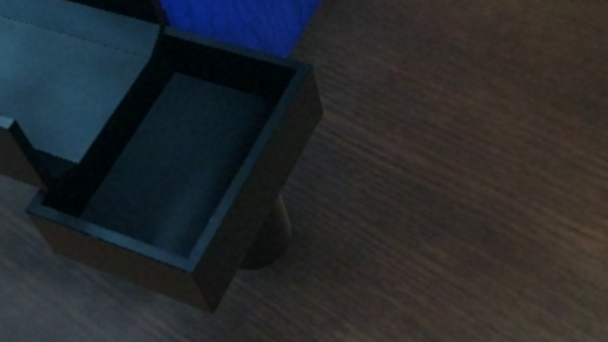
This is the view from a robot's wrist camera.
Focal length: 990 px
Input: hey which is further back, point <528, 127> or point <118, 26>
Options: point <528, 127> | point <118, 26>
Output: point <528, 127>
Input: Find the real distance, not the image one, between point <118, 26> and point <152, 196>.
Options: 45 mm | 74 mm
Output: 45 mm
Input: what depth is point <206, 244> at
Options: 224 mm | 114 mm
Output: 224 mm
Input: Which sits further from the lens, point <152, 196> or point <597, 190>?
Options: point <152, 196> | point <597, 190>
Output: point <597, 190>
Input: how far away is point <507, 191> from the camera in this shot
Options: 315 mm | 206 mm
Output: 315 mm
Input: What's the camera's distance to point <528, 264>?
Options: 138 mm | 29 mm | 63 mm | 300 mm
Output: 300 mm
